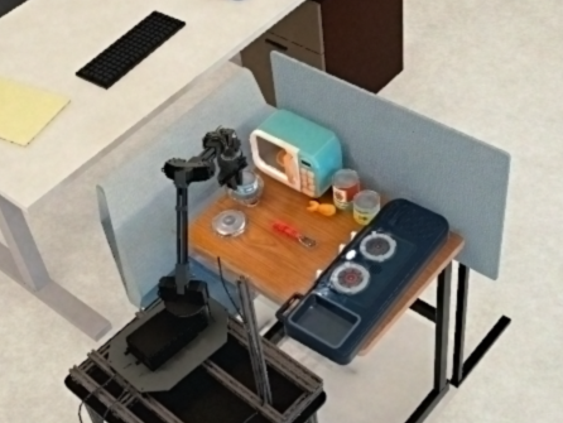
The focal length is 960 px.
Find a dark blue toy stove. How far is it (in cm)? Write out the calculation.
Position in the image: (320, 325)
Edges: (338, 254), (398, 302)
Size in pixels = sqrt((398 - 338)^2 + (302 - 254)^2) = 77 px
True size ≈ 18.5 cm
Distance from the camera = focal length * true size / size in pixels = 960 * 18.5 / 77 = 230.6 cm
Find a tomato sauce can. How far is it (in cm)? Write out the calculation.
Position in the image: (340, 179)
Edges: (345, 169), (345, 210)
Size in pixels = 210 - 169 = 41 px
True size ≈ 10.3 cm
Distance from the camera = focal length * true size / size in pixels = 960 * 10.3 / 41 = 241.2 cm
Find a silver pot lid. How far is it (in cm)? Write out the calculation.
Position in the image: (237, 219)
Edges: (211, 223), (248, 223)
Size in pixels = 248 - 211 = 37 px
True size ≈ 9.5 cm
Distance from the camera = focal length * true size / size in pixels = 960 * 9.5 / 37 = 246.5 cm
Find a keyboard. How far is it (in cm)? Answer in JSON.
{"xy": [159, 23], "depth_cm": 296.4}
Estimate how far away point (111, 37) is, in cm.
297.1
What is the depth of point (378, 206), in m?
2.348
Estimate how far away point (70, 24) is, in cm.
303.9
